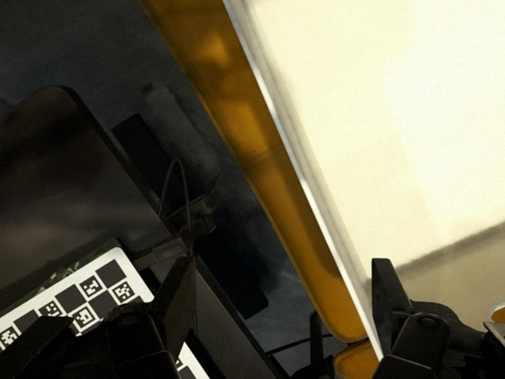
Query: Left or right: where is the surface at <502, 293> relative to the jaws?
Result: right
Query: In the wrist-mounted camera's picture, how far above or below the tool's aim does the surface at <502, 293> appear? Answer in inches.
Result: down: 4.6 inches
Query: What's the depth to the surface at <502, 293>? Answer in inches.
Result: 15.1 inches
